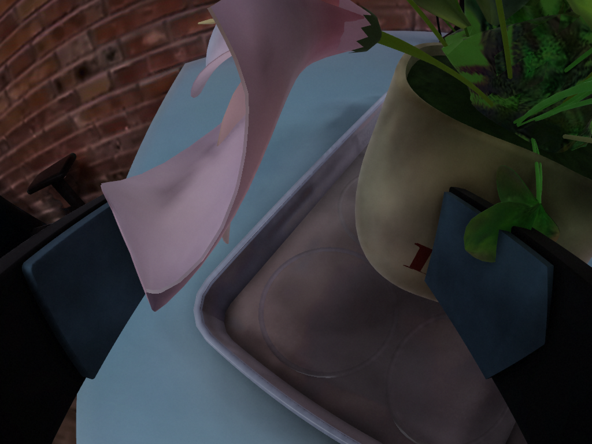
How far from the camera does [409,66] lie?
0.087 meters

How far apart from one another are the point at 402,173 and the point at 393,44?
4.3cm

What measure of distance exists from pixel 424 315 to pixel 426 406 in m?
0.057

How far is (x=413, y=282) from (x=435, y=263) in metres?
0.033

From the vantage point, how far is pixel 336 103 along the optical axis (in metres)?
0.313

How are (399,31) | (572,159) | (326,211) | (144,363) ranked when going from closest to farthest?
(572,159), (144,363), (326,211), (399,31)

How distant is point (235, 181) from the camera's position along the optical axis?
1.01 inches

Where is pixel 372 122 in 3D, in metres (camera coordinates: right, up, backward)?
(0.073, 0.096, -0.250)

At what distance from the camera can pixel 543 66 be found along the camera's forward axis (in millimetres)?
40

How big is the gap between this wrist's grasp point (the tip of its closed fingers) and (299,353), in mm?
109

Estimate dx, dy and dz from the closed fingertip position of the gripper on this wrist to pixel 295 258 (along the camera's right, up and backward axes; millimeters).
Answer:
(2, -20, -121)

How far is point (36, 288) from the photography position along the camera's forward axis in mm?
31

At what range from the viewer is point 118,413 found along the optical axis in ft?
0.438

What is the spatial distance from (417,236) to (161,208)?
0.257ft

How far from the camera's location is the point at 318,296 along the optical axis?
17.3 cm

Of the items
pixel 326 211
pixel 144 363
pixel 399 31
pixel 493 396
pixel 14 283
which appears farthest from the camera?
pixel 399 31

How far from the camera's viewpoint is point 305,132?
0.282m

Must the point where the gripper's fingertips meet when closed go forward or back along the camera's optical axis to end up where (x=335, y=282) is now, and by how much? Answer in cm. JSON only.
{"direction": "forward", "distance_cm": 10.6}

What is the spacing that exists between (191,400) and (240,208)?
153mm

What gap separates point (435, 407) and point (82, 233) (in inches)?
6.92

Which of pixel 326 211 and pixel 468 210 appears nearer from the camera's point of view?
pixel 468 210

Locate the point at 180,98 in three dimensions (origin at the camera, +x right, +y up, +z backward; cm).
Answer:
(-18.6, 19.9, -39.3)

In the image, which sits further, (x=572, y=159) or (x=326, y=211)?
(x=326, y=211)

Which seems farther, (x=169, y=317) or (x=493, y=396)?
(x=169, y=317)

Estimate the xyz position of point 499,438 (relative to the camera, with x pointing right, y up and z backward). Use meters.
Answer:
(0.119, -0.127, -0.096)

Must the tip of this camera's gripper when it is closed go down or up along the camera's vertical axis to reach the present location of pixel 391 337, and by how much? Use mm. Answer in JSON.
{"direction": "down", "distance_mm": 64}

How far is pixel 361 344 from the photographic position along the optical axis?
0.150 m
